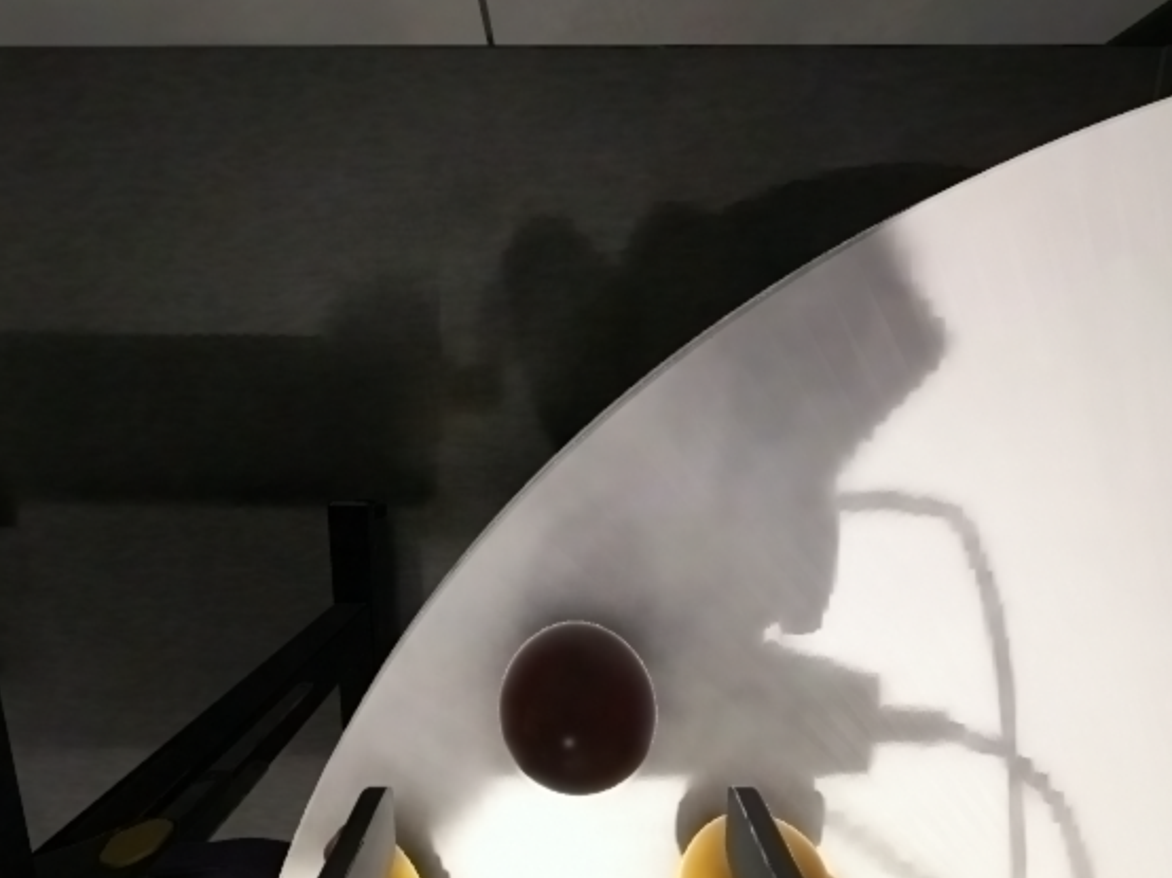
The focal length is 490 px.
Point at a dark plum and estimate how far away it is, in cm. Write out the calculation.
Pixel: (589, 684)
Opposite edges: (518, 650), (636, 768)
Apparent span = √((636 - 518)² + (768 - 650)²) = 167 px
Real span ≈ 5.0 cm
Depth = focal length · real span / apparent span = 490 · 5.0 / 167 = 14.7 cm
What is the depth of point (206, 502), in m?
0.95
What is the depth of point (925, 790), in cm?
19.9
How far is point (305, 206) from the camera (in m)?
0.86
